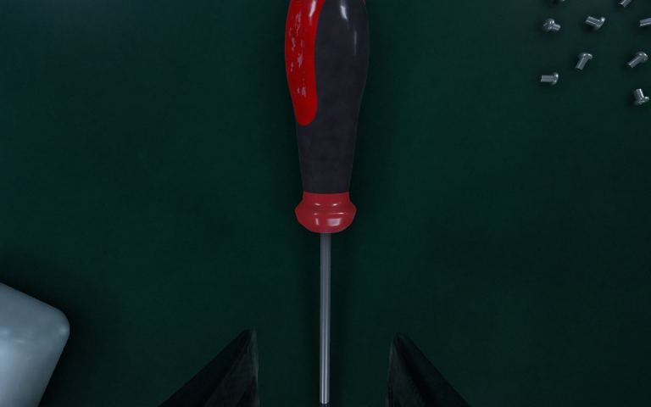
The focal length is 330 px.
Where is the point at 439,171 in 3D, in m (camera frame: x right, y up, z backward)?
(0.054, 0.015, -0.158)

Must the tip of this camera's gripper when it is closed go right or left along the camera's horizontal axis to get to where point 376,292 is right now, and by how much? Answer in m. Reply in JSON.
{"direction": "right", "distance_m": 0.027}

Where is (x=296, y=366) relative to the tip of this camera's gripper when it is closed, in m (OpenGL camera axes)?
(-0.014, -0.042, -0.076)

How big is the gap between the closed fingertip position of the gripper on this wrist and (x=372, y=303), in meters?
0.076

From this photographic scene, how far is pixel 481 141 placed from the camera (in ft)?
0.512

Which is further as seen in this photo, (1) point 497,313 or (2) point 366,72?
(1) point 497,313

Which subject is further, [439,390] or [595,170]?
[595,170]

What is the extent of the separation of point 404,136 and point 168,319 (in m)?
0.149

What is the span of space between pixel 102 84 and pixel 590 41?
0.226 m

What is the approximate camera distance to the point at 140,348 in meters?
0.171

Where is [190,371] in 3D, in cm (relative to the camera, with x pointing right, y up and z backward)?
(-7.1, -8.8, -17.3)

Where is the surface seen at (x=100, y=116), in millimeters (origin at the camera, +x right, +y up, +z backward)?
(-107, 41, -158)

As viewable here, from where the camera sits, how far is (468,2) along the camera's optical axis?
14.9cm

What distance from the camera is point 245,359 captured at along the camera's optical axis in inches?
3.19

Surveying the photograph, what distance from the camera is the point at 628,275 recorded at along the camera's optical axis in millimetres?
163

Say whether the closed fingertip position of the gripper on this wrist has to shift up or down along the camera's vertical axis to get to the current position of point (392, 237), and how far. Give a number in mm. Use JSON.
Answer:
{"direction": "up", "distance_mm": 26}

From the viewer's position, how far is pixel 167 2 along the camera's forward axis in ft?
0.495

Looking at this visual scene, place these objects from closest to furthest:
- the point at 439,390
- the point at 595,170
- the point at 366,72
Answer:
1. the point at 439,390
2. the point at 366,72
3. the point at 595,170

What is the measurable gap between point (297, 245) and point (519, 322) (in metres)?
0.118

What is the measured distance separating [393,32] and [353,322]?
0.461 feet

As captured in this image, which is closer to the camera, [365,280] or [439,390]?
[439,390]

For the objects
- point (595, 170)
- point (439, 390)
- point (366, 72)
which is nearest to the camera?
point (439, 390)

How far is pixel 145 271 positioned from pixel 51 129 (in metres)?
0.081

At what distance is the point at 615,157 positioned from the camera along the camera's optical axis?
0.156 m

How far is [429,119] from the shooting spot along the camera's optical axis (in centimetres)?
15.5

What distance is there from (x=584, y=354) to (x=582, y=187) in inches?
3.36

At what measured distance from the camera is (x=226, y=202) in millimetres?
162
